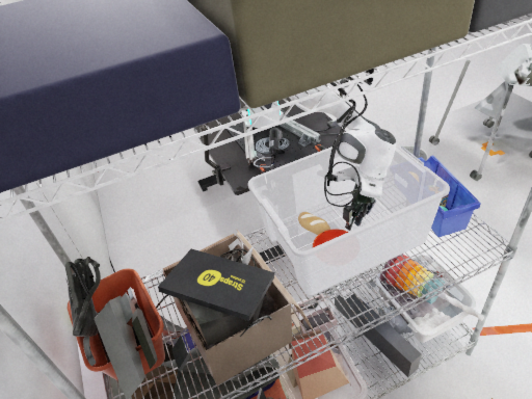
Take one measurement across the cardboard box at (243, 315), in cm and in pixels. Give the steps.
Real size ≈ 28.8 cm
Opposite edges: (194, 341), (288, 293)
Apparent size = √((288 − 194)² + (341 − 293)²) = 106 px
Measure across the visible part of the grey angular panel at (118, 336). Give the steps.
Real size ≈ 21.0 cm
Opposite edges: (106, 304), (137, 388)
Apparent size = √((137 − 106)² + (388 − 304)²) = 90 px
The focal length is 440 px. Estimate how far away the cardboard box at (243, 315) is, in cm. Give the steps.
Depth = focal length × real size ÷ apparent size = 440 × 28.8 ÷ 106 = 119.5 cm
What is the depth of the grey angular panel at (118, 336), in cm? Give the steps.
Depth = focal length × real size ÷ apparent size = 440 × 21.0 ÷ 90 = 102.7 cm
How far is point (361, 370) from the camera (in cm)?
194.1
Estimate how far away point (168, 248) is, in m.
2.619
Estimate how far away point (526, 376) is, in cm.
184.0
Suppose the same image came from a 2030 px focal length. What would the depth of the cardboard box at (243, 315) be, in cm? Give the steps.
Depth = focal length × real size ÷ apparent size = 2030 × 28.8 ÷ 106 = 551.5 cm
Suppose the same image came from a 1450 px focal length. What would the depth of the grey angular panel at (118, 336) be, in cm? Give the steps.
Depth = focal length × real size ÷ apparent size = 1450 × 21.0 ÷ 90 = 338.3 cm
